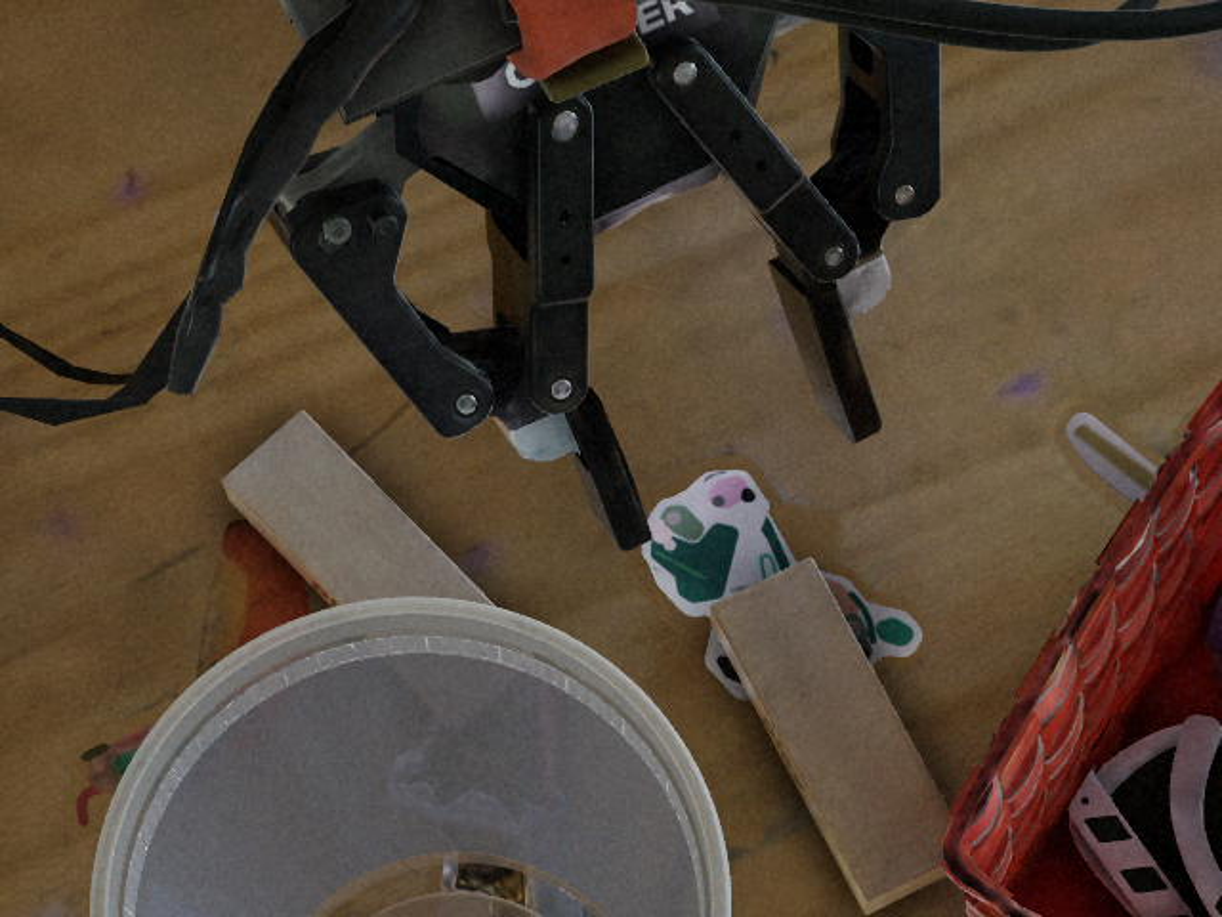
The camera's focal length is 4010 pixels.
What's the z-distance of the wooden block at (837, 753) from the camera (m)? 0.865 m
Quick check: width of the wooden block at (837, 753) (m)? 0.027 m
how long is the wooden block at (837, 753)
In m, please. 0.076 m
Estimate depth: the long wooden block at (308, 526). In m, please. 0.886 m
